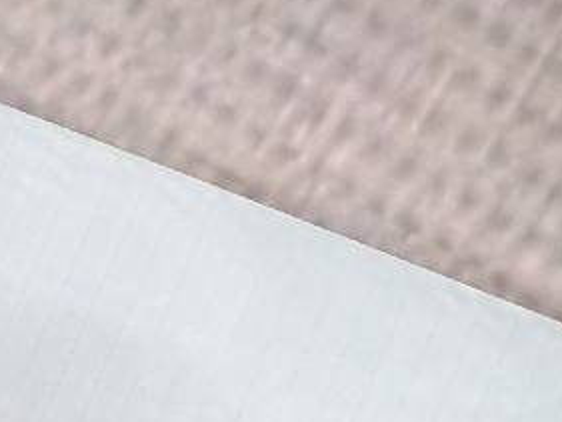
[request] For this image, determine the depth of the surface at x=289, y=163. Give it in cm. Number only.
[reply] 83.7
[request] For this image, determine the depth of the surface at x=71, y=183. Give it in cm. Number only.
[reply] 84.1
[request] For this image, determine the depth of the surface at x=67, y=89. Give it in cm. Number only.
[reply] 85.2
[request] For this image, determine the depth of the surface at x=505, y=35. Give it in cm. Number only.
[reply] 83.6
[request] For this image, determine the depth of the surface at x=247, y=133. Give it in cm. Number only.
[reply] 84.1
[request] For this image, determine the depth of the surface at x=527, y=207. Give it in cm. Number only.
[reply] 82.4
